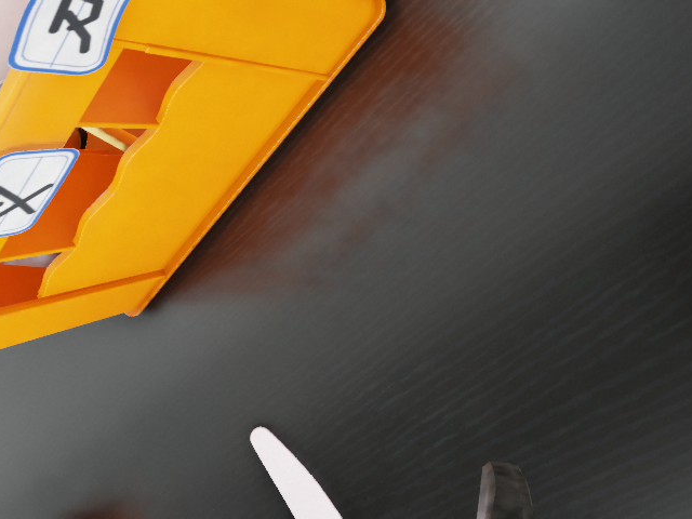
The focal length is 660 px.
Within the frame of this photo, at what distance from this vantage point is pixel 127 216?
9.64 inches

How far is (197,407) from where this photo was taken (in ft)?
1.053

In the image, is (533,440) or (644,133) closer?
(644,133)

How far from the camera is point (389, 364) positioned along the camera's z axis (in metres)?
0.264

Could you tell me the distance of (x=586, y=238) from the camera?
0.219 m

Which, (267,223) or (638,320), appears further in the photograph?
(267,223)

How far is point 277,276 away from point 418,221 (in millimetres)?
72

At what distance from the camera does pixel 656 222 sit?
20.7 centimetres

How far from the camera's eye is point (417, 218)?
0.248 metres

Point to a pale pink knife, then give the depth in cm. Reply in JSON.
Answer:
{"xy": [310, 505], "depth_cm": 29.2}

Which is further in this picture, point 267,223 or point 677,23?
point 267,223

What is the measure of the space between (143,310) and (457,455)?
17.0cm

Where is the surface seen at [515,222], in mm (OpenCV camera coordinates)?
(60, -13, 230)

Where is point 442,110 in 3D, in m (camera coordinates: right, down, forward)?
(0.035, -0.054, 0.236)

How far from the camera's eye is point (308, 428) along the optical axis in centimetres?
28.9

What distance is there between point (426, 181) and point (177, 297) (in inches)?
5.52

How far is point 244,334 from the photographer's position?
299 millimetres

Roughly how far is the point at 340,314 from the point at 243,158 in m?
0.075
